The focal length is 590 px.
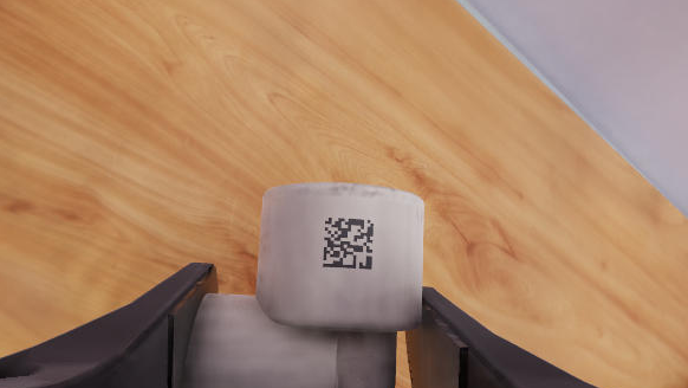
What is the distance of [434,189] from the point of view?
1.272ft

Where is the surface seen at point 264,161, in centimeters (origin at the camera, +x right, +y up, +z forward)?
(-4.4, 1.8, 32.4)

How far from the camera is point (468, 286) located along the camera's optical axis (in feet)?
1.29

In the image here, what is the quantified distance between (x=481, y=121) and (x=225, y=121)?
0.634 feet

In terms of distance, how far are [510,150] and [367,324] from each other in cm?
34.1

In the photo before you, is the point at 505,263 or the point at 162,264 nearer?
the point at 162,264

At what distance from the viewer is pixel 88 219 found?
0.27 meters

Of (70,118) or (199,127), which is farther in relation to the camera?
(199,127)

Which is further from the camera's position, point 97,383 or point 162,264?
point 162,264

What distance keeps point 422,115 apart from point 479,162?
57mm

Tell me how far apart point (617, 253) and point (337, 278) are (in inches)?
17.01

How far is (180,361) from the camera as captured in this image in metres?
0.11

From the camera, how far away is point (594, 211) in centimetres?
47.6

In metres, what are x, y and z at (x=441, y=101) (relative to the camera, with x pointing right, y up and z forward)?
(0.066, 0.063, 0.402)

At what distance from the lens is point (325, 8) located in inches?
14.19

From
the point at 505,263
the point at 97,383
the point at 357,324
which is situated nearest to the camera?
the point at 97,383

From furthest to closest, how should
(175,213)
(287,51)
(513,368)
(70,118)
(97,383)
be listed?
(287,51), (175,213), (70,118), (513,368), (97,383)

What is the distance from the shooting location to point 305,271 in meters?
0.12

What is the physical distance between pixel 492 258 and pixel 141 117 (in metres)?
0.25

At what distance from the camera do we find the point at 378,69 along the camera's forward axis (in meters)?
0.38

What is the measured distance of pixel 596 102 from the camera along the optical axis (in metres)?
0.50

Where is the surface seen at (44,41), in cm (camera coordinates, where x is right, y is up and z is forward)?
(-13.9, 7.0, 27.2)

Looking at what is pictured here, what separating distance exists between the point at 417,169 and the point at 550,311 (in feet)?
0.50
